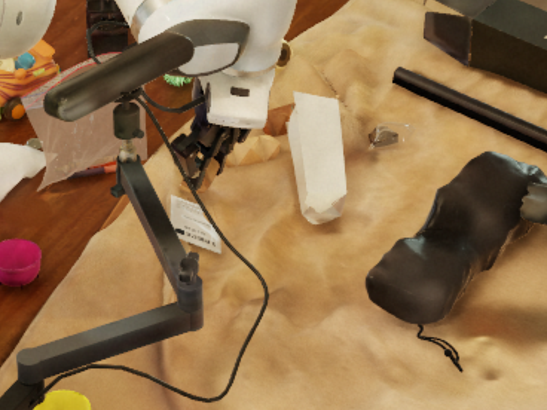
Distance of the yellow bowl located at (67, 409) from the lens? (Unit: feet) Number only.
8.7
How far away does the black pouch located at (421, 284) sit from the point where this was shot? (Unit: feet) Number only.
9.1
dist the spot at pixel (540, 223) to the white box located at (317, 115)? (Unit: feet) Number only.
1.0
does the camera sit more than 25 ft from the long black box located at (492, 28)
(Y/N)
N.
Estimate, in the real 3D scene, the distance from the black rod located at (448, 97) to the spot at pixel (357, 229). (Unit: feet) Number only.
0.9
Depth of the white box located at (317, 115) from the viewer? (Unit: feet) Number only.
9.8
